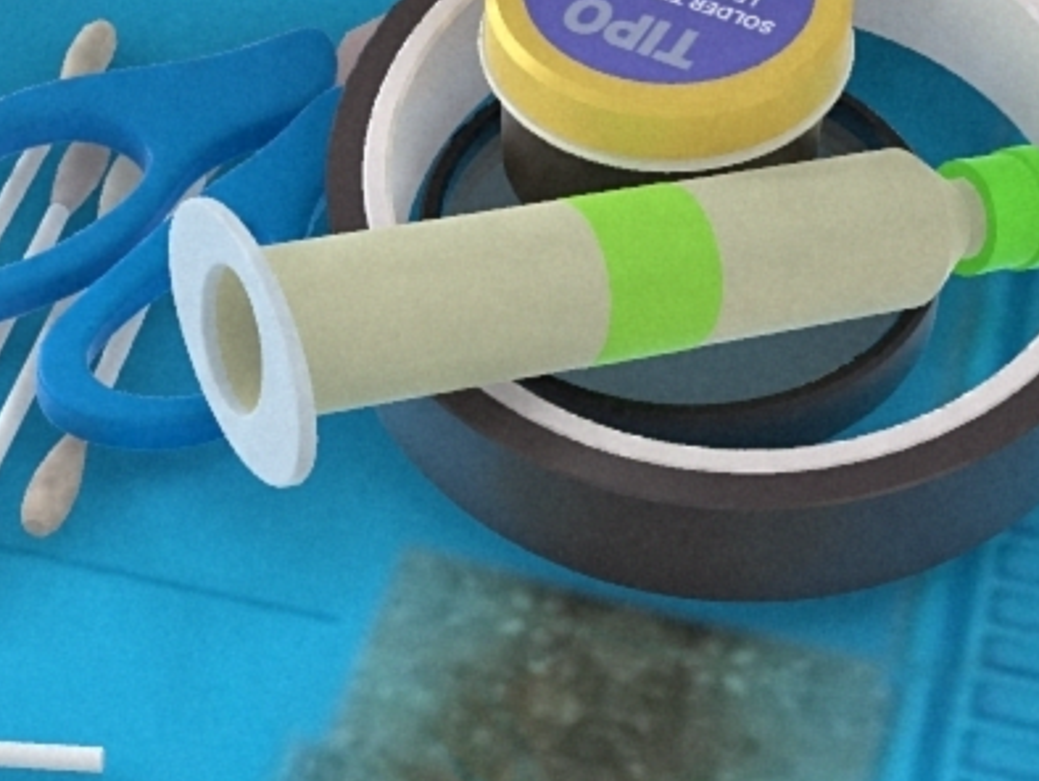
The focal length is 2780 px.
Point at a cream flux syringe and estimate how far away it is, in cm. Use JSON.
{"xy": [879, 254], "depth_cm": 30.0}
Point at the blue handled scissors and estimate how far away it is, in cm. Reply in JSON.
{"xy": [283, 109], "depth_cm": 34.4}
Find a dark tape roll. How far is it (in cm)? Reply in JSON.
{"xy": [396, 106], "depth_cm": 32.1}
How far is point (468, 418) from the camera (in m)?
0.295
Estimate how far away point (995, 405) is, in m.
0.289
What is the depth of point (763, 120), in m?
0.303
